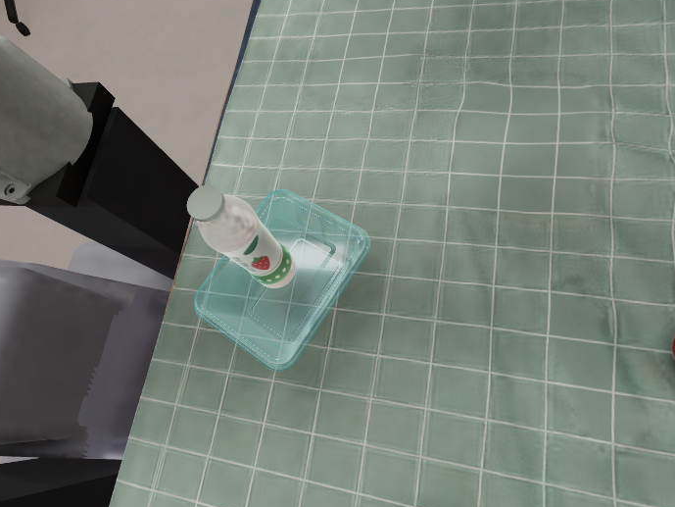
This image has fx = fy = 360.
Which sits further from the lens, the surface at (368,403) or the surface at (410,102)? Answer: the surface at (410,102)
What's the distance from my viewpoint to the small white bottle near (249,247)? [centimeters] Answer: ~23.7 cm
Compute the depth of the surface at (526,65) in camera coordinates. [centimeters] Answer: ~41.1 cm
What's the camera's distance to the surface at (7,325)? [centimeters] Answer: ~41.0 cm
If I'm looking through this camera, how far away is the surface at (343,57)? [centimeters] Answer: ~47.4 cm
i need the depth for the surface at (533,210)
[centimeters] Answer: ~34.5 cm
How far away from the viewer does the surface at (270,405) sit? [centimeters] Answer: ~32.4 cm
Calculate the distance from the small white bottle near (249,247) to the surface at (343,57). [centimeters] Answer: ~33.7 cm
